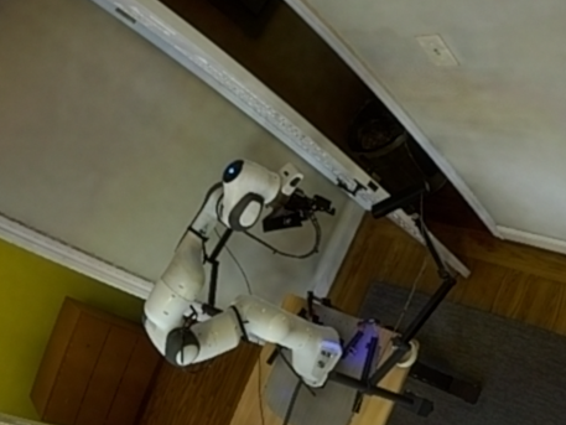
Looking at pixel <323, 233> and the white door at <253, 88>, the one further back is pixel <323, 233>.
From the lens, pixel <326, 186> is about 2.82 m away.
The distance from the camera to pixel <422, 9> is 1.15 m.
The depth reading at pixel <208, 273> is 2.41 m.
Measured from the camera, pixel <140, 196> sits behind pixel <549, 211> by 0.35 m.
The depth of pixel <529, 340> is 1.97 m.
